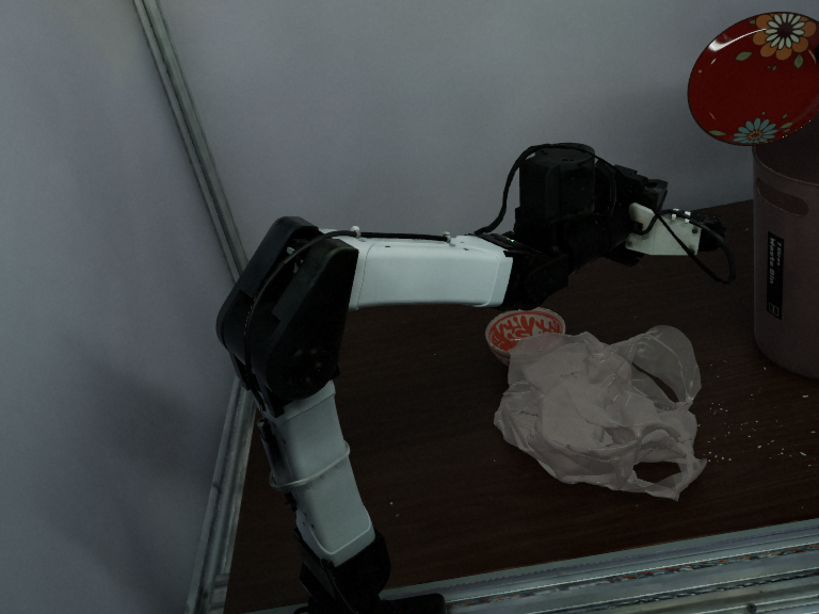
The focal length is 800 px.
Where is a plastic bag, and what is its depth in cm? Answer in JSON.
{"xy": [605, 397], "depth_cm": 98.0}
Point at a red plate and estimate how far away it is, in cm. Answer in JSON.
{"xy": [731, 91], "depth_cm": 91.8}
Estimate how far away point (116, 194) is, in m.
1.002
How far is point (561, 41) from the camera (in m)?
1.287
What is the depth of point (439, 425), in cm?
109.0
